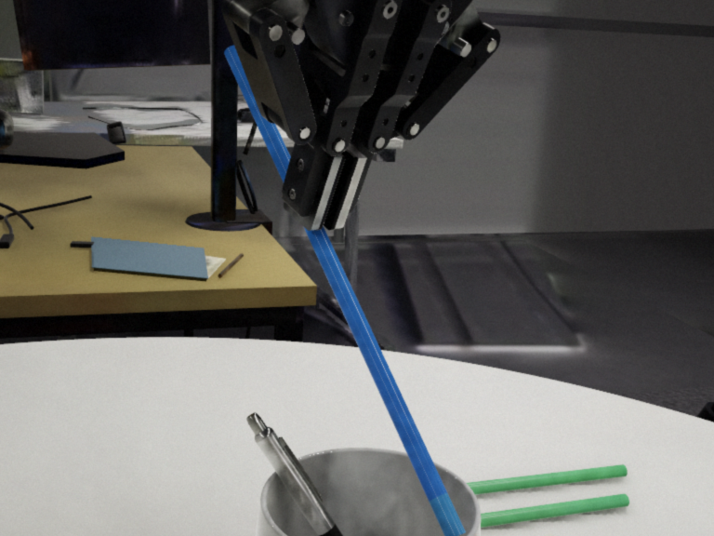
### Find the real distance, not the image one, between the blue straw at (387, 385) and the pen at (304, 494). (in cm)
approx 6.0cm

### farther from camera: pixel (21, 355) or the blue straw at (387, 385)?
Pixel (21, 355) lies farther out.

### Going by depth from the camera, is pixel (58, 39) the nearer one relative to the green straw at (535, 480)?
No.

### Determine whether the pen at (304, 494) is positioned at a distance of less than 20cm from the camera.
No.

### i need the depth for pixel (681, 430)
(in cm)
Approximately 64.1cm.

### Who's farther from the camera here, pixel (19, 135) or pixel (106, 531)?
I think pixel (19, 135).

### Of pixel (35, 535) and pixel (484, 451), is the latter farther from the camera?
Yes.

